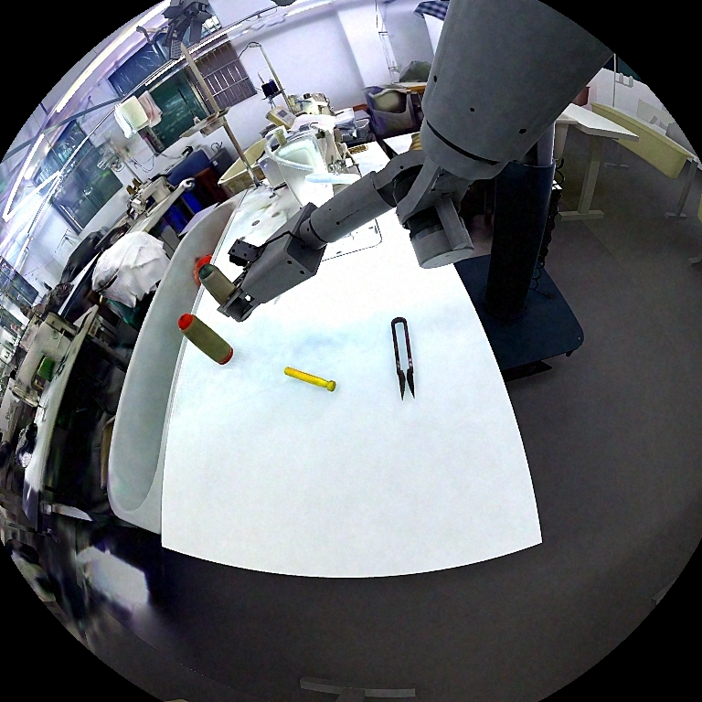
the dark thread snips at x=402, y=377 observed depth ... 13.0 inches.
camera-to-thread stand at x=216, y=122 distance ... 22.1 inches.
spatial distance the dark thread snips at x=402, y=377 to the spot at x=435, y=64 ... 12.1 inches.
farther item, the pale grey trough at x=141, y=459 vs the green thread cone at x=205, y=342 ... The pale grey trough.
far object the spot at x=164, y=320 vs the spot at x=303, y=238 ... The spot at x=164, y=320.
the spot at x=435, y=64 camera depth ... 2.4 inches.
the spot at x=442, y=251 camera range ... 6.9 inches.
